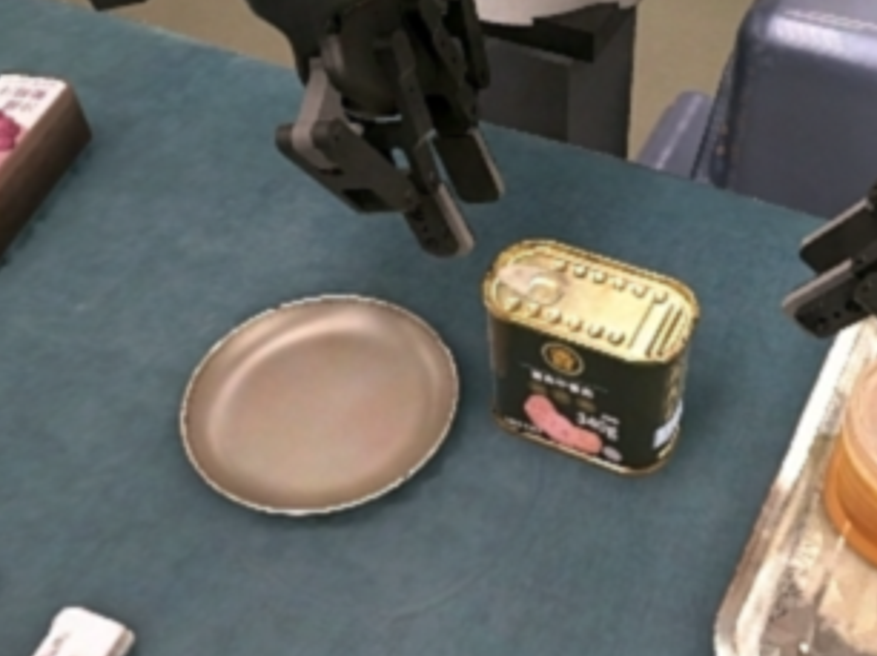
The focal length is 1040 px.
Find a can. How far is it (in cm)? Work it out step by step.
Location: (591, 382)
Edge pixels: (487, 326), (684, 389)
Size in the image = √((684 − 487)² + (389 − 326)²) = 207 px
True size ≈ 9.6 cm
Depth = focal length × true size ÷ size in the image = 1040 × 9.6 ÷ 207 = 48.2 cm
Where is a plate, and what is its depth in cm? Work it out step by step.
Location: (331, 385)
Edge pixels: (186, 449), (452, 360)
Size in the image = √((452 − 186)² + (449 − 360)²) = 280 px
True size ≈ 13.9 cm
Depth = focal length × true size ÷ size in the image = 1040 × 13.9 ÷ 280 = 51.6 cm
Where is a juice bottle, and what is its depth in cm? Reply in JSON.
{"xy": [7, 161], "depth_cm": 60.4}
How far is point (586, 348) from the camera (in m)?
0.455
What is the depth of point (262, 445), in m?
0.524
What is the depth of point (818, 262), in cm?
42.3
